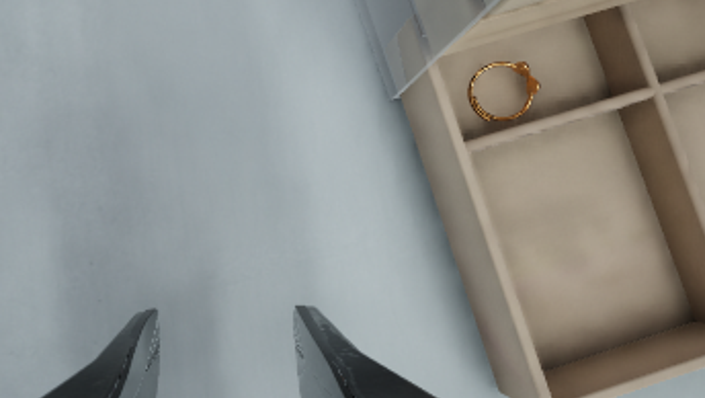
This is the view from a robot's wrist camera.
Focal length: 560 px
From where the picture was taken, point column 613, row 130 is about twenty-three centimetres away.
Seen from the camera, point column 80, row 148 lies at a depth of nineteen centimetres.
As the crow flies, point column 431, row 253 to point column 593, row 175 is six centimetres.
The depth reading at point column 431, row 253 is twenty-one centimetres.
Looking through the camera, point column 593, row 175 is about twenty-two centimetres away.
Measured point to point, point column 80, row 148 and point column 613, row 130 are twenty centimetres apart.
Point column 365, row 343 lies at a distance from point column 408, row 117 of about eight centimetres.
